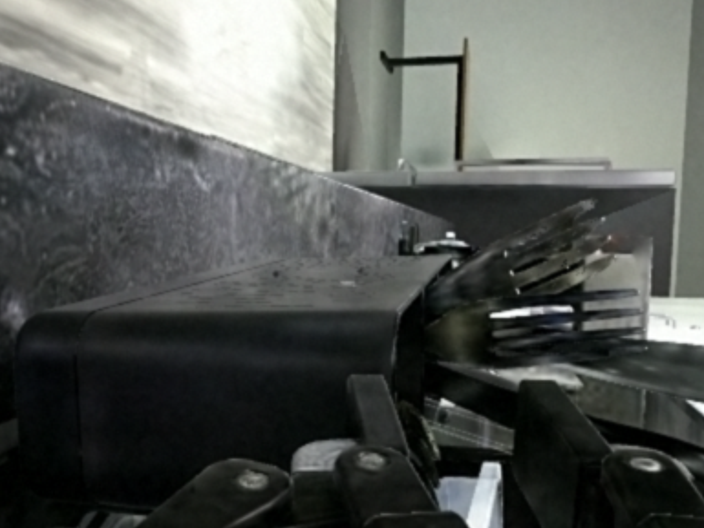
### i need the depth for pixel <302, 196>
About 78.6 centimetres.

### The fork at <474, 282> is how far from the camera?
About 29.2 centimetres.

### quick q: the transparent stick at <443, 422> under 18 centimetres from the cam? Answer yes or no.
No.

### Please give distance of the fork at <474, 282> from the transparent stick at <443, 422>.
About 5.2 centimetres.

### Compute the depth of pixel <86, 428> in camera coordinates.
About 21.9 centimetres.

